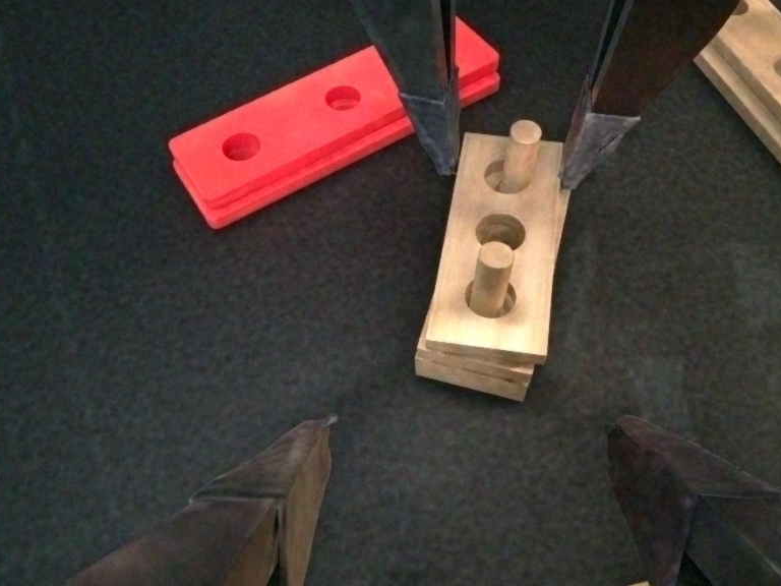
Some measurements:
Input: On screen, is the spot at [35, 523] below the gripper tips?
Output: Yes.
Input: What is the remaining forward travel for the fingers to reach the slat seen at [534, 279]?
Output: 5 cm.
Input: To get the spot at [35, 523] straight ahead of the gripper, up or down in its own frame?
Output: Down.
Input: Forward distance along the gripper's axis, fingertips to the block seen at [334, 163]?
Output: 11 cm.
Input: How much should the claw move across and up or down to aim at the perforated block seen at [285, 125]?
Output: 5 cm to the left; 2 cm up.
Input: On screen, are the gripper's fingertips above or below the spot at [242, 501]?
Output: Above.
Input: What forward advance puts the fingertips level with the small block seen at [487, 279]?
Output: 4 cm.
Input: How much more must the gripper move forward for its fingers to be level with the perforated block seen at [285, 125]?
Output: 11 cm.
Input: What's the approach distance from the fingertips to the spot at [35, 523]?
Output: 2 cm.
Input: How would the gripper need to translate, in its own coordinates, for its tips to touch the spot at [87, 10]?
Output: 14 cm to the left; 5 cm up; 18 cm forward.
